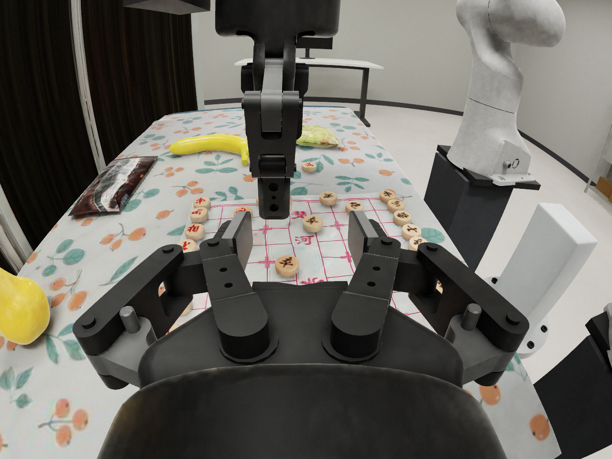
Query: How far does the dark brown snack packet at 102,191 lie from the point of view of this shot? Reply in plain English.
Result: Its depth is about 0.389 metres.
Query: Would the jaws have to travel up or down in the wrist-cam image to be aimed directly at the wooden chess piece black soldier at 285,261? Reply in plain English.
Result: Down, in the image.
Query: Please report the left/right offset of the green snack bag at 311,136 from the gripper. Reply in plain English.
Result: Around 0.022 metres right.
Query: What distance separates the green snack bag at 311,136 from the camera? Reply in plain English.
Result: 0.559 metres or so.
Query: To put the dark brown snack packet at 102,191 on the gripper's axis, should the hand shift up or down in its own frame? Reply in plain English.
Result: For pointing at the dark brown snack packet at 102,191, the required vertical shift in gripper coordinates is down.
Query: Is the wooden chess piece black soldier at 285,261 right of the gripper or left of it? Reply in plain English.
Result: Left for the wooden chess piece black soldier at 285,261.
